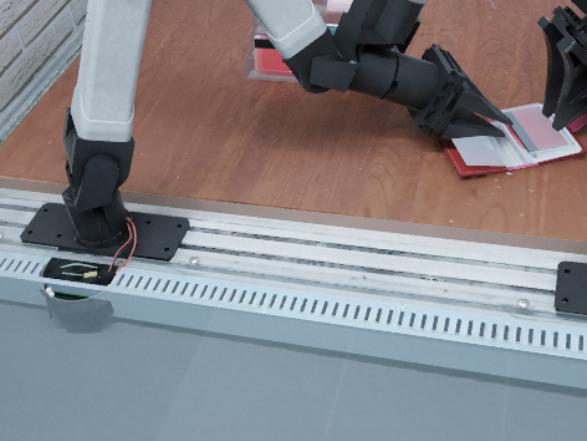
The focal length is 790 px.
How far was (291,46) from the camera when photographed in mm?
832

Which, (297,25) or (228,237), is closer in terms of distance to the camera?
(297,25)

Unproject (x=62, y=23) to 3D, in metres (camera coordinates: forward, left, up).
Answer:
(1.363, 0.398, 0.337)

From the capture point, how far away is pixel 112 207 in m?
0.881

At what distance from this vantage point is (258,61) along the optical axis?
114.9 centimetres

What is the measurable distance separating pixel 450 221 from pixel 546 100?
20.7cm

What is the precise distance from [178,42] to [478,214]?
599 mm

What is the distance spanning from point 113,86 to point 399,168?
360mm

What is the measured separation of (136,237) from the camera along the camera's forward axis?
884mm

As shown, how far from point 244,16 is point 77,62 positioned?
0.277m

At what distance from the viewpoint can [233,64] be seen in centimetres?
119.0

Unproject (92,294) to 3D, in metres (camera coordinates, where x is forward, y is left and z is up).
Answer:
(0.862, 0.224, -0.082)

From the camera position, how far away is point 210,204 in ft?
3.150

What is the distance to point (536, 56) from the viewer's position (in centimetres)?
111.8

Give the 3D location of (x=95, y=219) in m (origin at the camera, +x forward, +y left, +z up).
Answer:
(0.875, 0.223, 0.000)

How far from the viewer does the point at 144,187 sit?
988 mm

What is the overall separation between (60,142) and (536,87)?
64.4 centimetres

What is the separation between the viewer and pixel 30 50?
1.279m

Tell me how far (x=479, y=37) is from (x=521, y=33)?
60 millimetres
